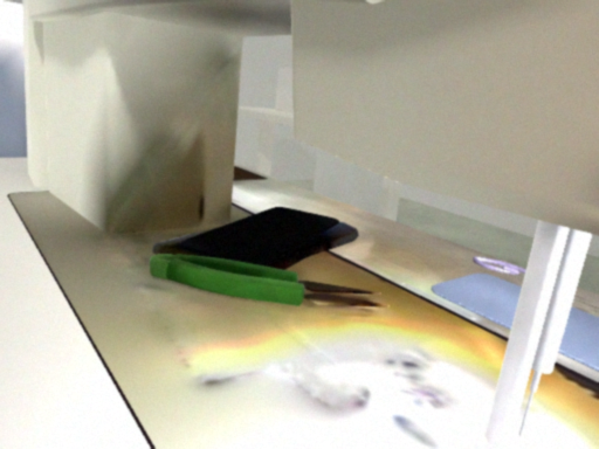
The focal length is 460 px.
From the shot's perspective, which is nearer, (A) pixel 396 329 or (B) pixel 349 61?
(B) pixel 349 61

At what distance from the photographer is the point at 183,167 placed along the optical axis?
1.198 ft

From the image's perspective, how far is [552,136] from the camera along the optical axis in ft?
0.330

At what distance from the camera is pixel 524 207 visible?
0.353 ft

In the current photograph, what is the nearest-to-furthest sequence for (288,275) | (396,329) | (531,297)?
1. (531,297)
2. (396,329)
3. (288,275)

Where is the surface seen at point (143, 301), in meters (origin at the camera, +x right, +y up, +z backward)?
(-0.084, -0.041, -0.251)

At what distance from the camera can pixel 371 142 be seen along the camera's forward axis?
5.61 inches

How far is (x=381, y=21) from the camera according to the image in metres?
0.134

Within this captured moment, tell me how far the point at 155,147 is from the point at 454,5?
10.80 inches

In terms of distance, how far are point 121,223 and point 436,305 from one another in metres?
0.232

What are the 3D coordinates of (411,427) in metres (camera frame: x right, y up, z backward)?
(0.042, -0.077, -0.175)

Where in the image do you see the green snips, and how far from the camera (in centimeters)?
(215, 276), 26.4 centimeters

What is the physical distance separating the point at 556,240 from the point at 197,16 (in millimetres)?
239

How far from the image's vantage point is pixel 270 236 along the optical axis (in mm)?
355

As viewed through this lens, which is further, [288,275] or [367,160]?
[288,275]

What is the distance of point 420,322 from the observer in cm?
26.0

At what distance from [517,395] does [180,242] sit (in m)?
0.244

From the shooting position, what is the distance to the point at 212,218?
1.295 feet
